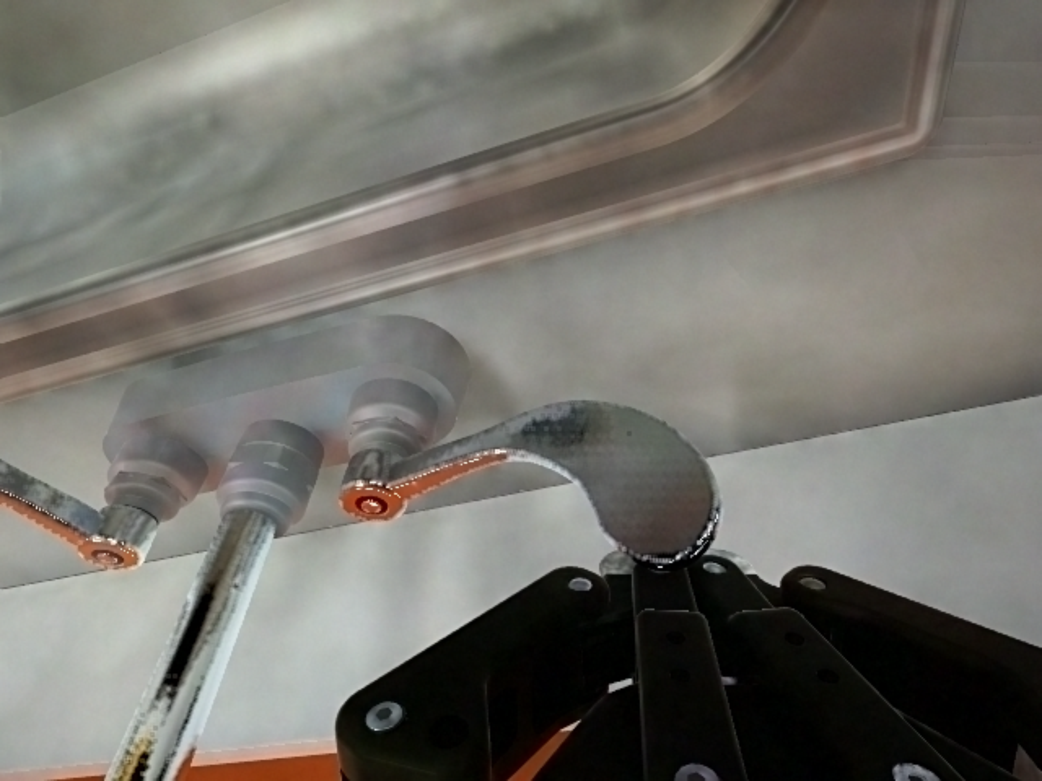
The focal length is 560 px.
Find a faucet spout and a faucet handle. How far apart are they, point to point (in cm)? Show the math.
Faucet spout: pixel (165, 716), depth ≈ 14.4 cm
Faucet handle: pixel (109, 549), depth ≈ 19.2 cm
Offset across the image ≈ 5.7 cm
Depth offset = 19.2 - 14.4 = 4.8 cm
Distance = √(offset across the image² + depth offset²) = √(5.7² + 4.8²) = 7.5 cm
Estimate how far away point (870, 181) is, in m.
0.173
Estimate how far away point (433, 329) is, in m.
0.207
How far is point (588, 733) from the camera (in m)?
0.083
